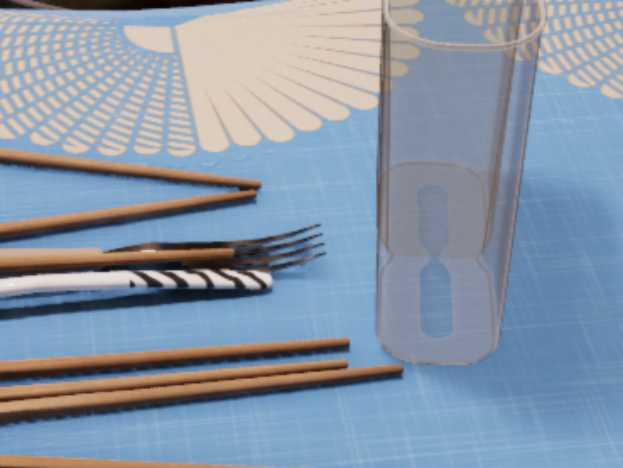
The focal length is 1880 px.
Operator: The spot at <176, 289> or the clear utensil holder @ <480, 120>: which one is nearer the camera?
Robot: the clear utensil holder @ <480, 120>
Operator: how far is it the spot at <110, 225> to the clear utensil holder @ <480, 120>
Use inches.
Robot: around 8.0 inches
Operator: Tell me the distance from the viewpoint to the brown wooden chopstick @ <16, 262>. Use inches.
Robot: around 29.3 inches
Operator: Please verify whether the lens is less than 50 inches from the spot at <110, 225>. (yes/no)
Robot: yes
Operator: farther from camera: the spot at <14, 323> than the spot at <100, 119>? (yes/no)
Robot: no
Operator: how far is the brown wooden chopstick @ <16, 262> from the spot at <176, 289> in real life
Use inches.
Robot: around 2.5 inches
